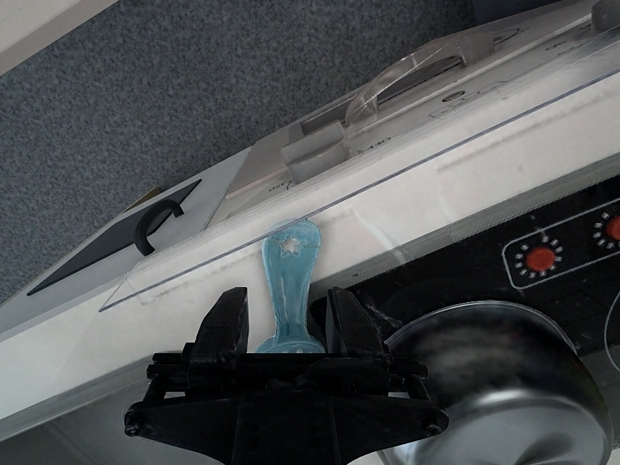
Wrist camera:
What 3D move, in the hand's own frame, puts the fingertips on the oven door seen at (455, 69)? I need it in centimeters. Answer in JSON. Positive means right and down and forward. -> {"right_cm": 13.5, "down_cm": -10.7, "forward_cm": 17.8}
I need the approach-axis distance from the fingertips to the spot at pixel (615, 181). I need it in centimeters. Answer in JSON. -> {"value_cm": 1.4}
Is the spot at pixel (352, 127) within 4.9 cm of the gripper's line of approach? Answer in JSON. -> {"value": false}
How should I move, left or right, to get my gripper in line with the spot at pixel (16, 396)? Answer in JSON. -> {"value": "left"}
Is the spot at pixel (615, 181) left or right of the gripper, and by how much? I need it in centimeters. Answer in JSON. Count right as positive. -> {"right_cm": 14.7}
